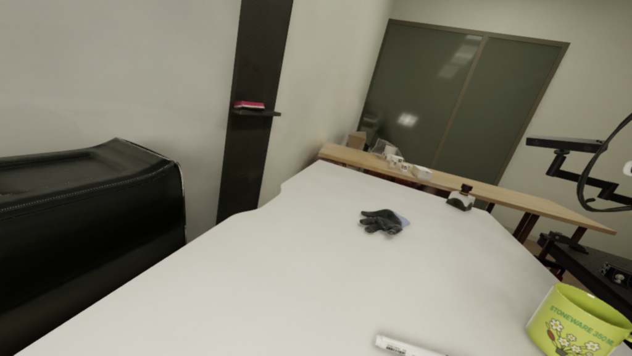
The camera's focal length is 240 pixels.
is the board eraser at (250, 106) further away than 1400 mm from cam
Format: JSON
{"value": false}

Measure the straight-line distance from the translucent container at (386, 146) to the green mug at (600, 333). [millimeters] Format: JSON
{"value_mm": 1660}

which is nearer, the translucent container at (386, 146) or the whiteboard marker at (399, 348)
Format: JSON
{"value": "whiteboard marker"}

